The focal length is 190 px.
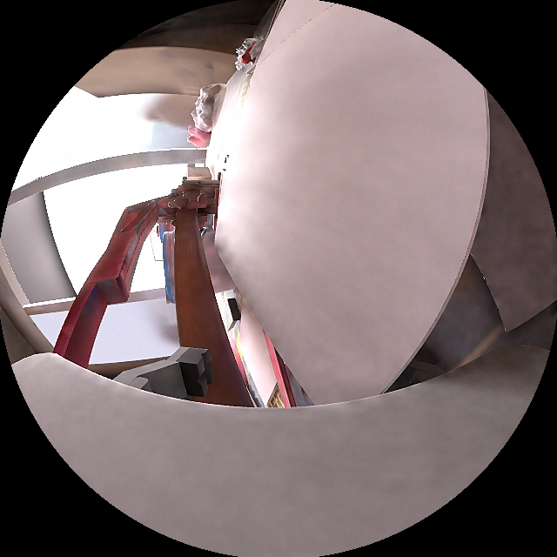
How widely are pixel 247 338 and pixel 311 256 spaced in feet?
1.537

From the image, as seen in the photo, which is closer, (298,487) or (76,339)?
(298,487)

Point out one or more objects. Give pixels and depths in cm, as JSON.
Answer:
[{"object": "long tile", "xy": [395, 159], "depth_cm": 4.0}]

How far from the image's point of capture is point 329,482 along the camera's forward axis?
0.62 inches

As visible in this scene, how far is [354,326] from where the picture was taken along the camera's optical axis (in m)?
0.056

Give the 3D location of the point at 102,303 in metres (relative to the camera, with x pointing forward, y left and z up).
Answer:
(0.150, 0.195, -0.027)

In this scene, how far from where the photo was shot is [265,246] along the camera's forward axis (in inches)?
4.21

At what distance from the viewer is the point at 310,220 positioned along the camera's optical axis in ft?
0.242

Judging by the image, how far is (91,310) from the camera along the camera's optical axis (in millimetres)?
128

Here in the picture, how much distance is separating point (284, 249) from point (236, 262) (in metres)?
0.071

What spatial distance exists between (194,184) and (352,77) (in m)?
0.464

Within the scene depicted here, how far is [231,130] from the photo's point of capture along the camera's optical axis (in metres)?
0.460

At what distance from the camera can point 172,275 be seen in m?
0.429

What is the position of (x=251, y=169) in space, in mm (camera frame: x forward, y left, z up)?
(126, 20, 80)

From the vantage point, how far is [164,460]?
0.017 m

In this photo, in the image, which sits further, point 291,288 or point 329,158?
point 291,288

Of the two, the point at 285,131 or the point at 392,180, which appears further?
the point at 285,131

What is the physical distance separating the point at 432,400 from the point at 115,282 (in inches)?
9.59
